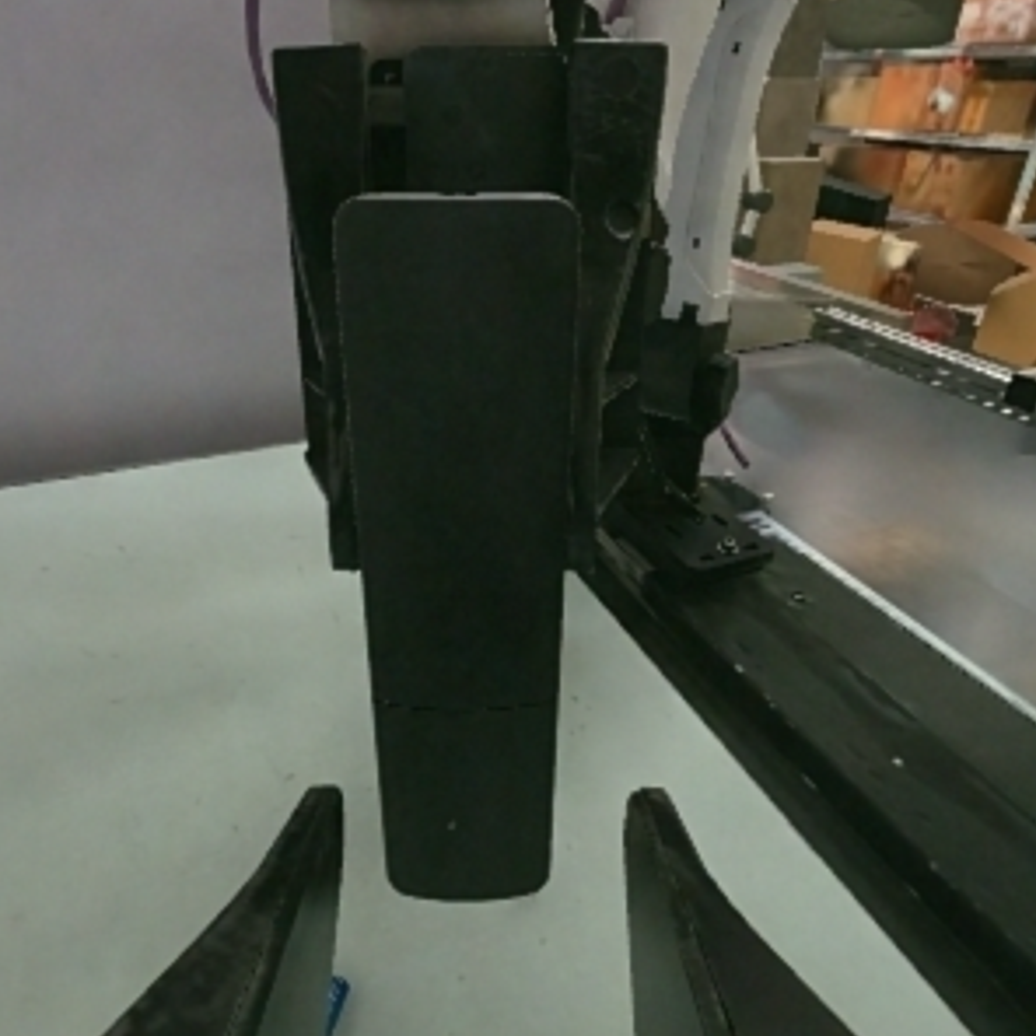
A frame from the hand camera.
Side to side, the width of the black remote control at [439, 337] is about 1.5 in.
The estimated depth of the black remote control at [439, 337] from the camera is 4.6 in.
